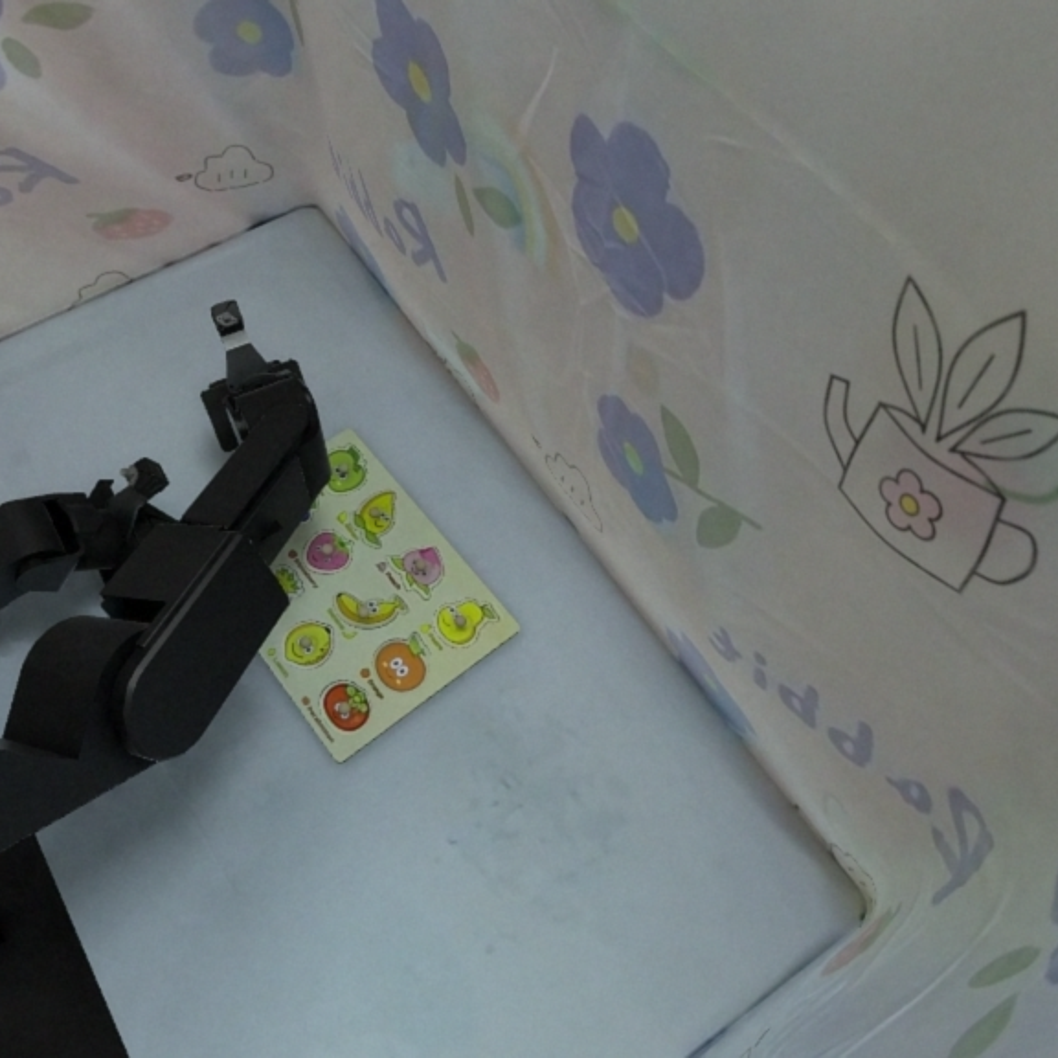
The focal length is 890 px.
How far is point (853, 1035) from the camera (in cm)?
49.5
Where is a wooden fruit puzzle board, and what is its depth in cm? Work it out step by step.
Pixel: (392, 680)
Endpoints: (261, 657), (435, 527)
Size in the image = sqrt((435 - 261)^2 + (657 - 527)^2) = 217 px
True size: about 22.3 cm
Depth = focal length * true size / size in the image = 890 * 22.3 / 217 = 91.5 cm
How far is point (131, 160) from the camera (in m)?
0.920
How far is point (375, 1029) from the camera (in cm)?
74.2
